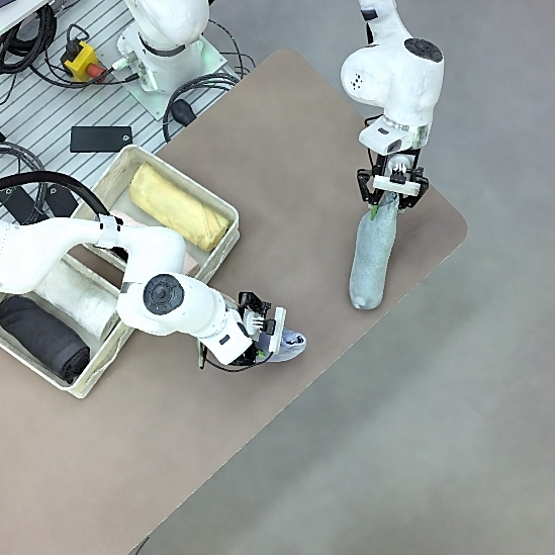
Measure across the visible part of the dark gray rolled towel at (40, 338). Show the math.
Actual size ≈ 8.9 cm
Edges: (29, 352), (57, 318)
Apparent size = sqrt((57 - 29)^2 + (352 - 318)^2) = 44 px
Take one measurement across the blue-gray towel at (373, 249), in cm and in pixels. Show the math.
Actual size ≈ 7.4 cm
Edges: (356, 246), (390, 253)
Apparent size = sqrt((390 - 356)^2 + (253 - 246)^2) = 35 px
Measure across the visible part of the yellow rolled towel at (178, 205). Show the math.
Actual size ≈ 7.9 cm
Edges: (164, 224), (187, 194)
Apparent size = sqrt((187 - 164)^2 + (224 - 194)^2) = 38 px
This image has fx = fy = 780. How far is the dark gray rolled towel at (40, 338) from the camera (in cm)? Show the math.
Distance = focal length * actual size / apparent size = 780 * 8.9 / 44 = 157.8 cm
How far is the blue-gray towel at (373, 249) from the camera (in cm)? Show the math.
Distance = focal length * actual size / apparent size = 780 * 7.4 / 35 = 164.9 cm
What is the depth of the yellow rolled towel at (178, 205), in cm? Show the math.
Distance = focal length * actual size / apparent size = 780 * 7.9 / 38 = 162.2 cm
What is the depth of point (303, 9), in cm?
278.9
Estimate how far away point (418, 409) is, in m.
2.480
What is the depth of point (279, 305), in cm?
165.6
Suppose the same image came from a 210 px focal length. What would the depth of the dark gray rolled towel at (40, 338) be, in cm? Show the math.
Distance = focal length * actual size / apparent size = 210 * 8.9 / 44 = 42.5 cm
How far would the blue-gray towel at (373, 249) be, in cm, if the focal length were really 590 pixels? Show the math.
Distance = focal length * actual size / apparent size = 590 * 7.4 / 35 = 124.7 cm
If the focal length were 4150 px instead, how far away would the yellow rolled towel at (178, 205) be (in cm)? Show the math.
Distance = focal length * actual size / apparent size = 4150 * 7.9 / 38 = 862.8 cm
